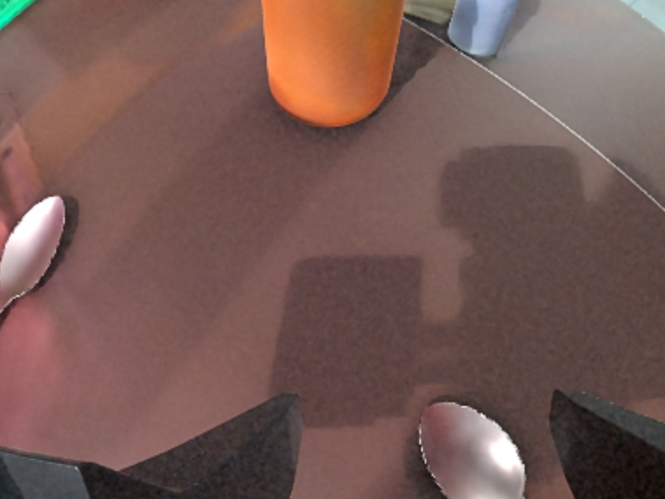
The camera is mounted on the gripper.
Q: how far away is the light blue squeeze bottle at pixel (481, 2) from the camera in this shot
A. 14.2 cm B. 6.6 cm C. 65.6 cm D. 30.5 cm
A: D.
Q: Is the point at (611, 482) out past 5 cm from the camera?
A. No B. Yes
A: B.
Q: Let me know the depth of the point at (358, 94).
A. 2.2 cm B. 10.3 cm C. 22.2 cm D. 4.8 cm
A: C.
